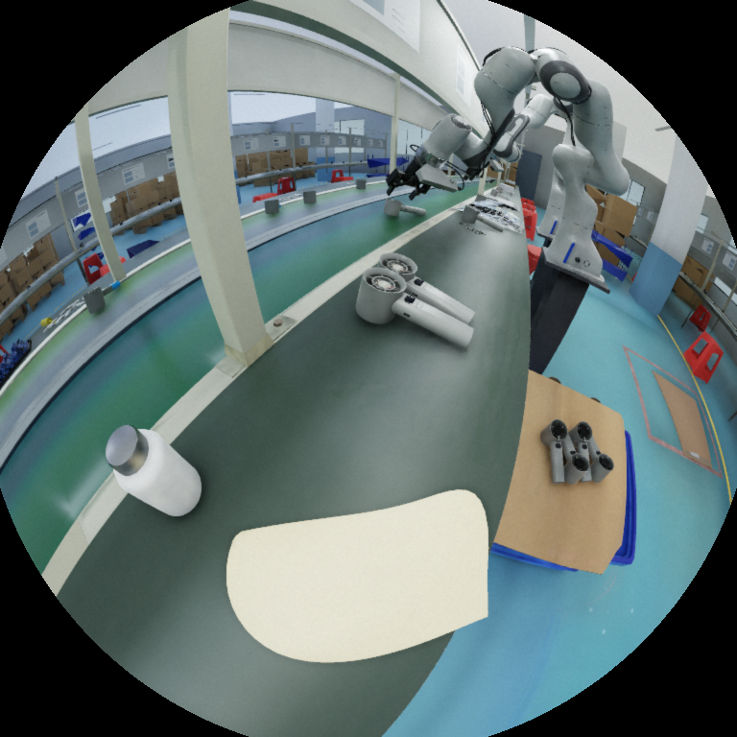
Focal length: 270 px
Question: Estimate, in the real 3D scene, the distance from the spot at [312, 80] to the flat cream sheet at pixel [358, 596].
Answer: Roughly 163.0 centimeters in a straight line.

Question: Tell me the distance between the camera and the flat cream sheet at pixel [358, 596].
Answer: 14.1 centimeters from the camera.

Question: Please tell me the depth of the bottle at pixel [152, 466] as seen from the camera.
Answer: Looks like 12.9 centimeters.

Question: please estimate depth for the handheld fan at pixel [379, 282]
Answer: The camera is 33.0 centimeters from the handheld fan at pixel [379, 282].

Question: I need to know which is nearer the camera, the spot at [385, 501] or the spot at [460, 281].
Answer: I'd say the spot at [385, 501].

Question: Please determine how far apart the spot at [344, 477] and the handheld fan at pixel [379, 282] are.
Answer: It comes to 23.6 centimeters.

